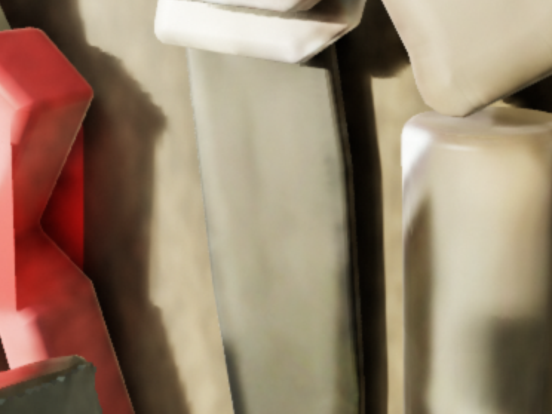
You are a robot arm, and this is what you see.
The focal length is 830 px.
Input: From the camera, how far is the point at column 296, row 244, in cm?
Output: About 13.4 centimeters
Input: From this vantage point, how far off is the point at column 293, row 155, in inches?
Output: About 5.1 inches
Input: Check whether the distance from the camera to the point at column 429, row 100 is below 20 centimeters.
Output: Yes
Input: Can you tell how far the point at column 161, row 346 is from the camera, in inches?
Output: About 6.2 inches
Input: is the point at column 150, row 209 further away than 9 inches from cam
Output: No
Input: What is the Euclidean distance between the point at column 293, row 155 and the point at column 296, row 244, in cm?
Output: About 1.5 centimeters
